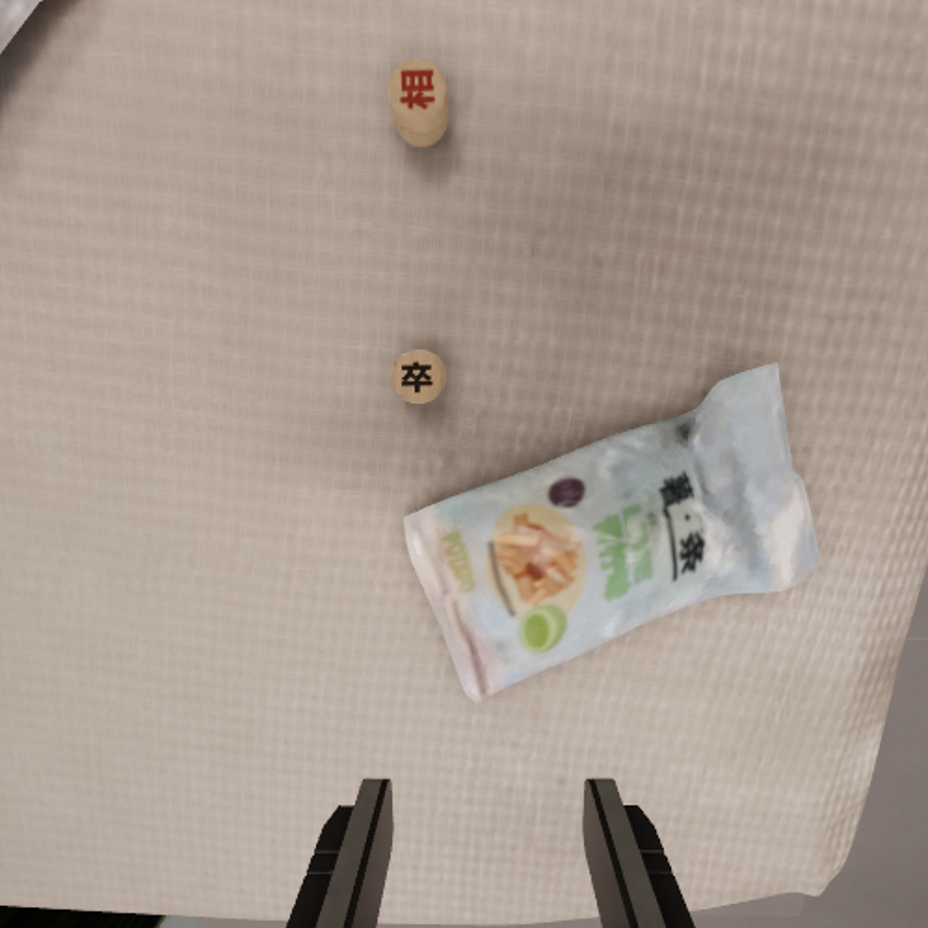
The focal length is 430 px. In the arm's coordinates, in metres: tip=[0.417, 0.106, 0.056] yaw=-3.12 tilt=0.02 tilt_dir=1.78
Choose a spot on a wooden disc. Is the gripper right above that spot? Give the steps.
Wooden disc: pixel (424, 93)
Where the gripper would land: (483, 589)
Offset right in the picture ≈ -0.024 m
Offset up in the picture ≈ 0.222 m
Picture right, in the arm's axes = (cos(yaw), sin(yaw)) = (cos(-3.12), sin(-3.12)) = (-1.000, -0.022)
Picture up, in the arm's axes = (-sin(yaw), cos(yaw)) = (0.022, -1.000)
Move = offset right * picture right + offset up * picture up = -0.024 * (-1.000, -0.022) + 0.222 * (0.022, -1.000) = (0.029, -0.221) m
New position = tip + move = (0.417, 0.106) + (0.029, -0.221) = (0.446, -0.115) m
Length of the move = sqrt(0.029^2 + (-0.221)^2) = 0.223 m
Lined up (within 0.02 m)? 0.223 >= 0.02, so no
